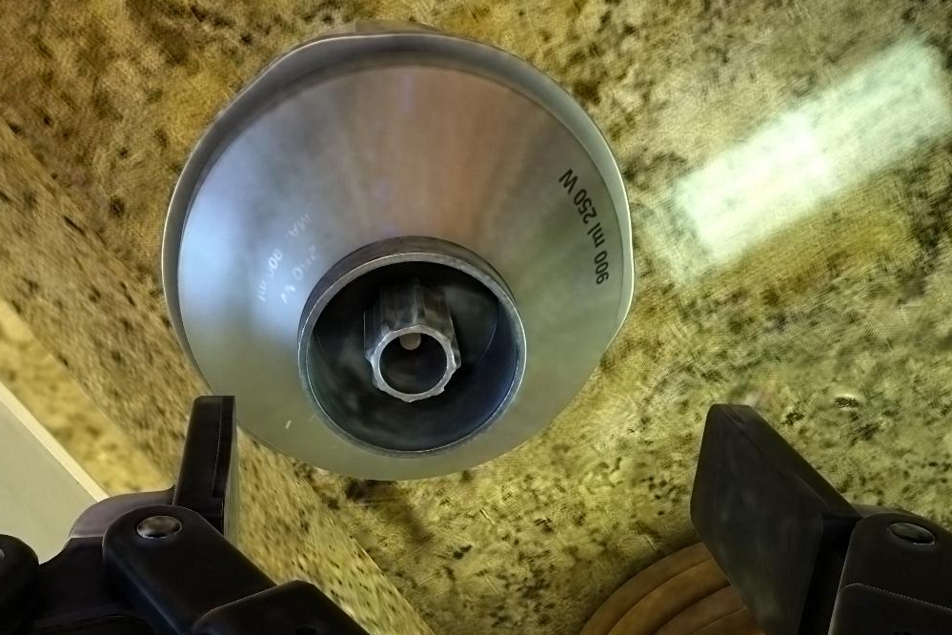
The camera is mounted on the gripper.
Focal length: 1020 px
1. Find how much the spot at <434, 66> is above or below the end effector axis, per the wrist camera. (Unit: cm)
Moving 4.8 cm up aligns it.
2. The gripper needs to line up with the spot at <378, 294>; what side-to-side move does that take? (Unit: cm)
0.6 cm left.
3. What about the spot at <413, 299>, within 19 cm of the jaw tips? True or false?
True
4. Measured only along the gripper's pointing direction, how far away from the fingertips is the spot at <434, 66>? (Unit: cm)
Approximately 11.6 cm.
